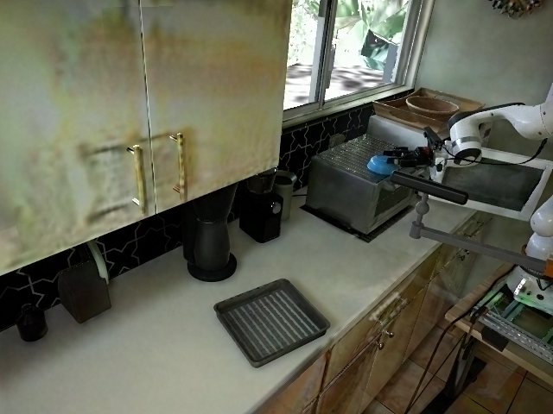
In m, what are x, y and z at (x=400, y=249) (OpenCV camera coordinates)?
(0.477, 0.164, 1.624)

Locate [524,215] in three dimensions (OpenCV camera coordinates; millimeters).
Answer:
(1068, 35, 1822)

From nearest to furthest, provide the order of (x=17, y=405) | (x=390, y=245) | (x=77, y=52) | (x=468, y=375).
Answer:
1. (x=77, y=52)
2. (x=17, y=405)
3. (x=390, y=245)
4. (x=468, y=375)

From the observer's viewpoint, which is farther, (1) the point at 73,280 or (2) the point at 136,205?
(1) the point at 73,280

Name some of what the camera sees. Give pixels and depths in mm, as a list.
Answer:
- blue bowl [380, 166]: 1594 mm
- dark grey baking tray [265, 329]: 1221 mm
- silver toaster oven [333, 195]: 1679 mm
- coffee maker [208, 205]: 1246 mm
- coffee grinder [255, 215]: 1543 mm
- knife block [85, 283]: 1166 mm

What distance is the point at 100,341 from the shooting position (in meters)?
1.14

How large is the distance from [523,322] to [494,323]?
146 mm

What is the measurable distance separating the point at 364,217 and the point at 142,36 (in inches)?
43.49

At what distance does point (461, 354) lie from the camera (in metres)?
1.54

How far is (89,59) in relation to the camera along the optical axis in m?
0.68

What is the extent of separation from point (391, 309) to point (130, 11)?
131.1 centimetres

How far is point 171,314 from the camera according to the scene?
124.7 cm

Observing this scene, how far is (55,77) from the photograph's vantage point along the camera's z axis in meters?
0.65

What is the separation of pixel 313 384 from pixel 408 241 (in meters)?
0.71

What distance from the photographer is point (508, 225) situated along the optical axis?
2374mm

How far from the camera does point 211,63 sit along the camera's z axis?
85.7cm

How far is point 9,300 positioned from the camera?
3.704 ft

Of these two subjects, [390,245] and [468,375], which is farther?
[468,375]
